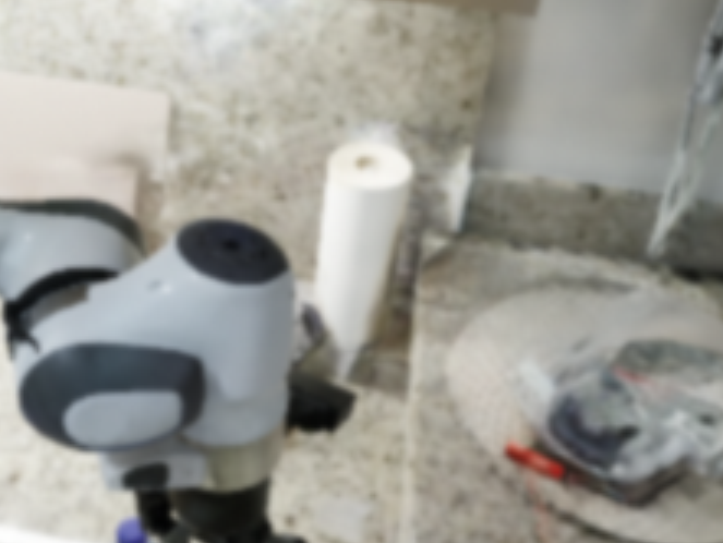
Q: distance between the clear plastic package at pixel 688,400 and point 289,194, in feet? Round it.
2
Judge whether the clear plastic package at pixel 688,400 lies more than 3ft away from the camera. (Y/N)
Y
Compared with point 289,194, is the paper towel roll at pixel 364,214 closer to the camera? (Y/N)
Y
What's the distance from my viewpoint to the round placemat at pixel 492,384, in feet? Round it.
4
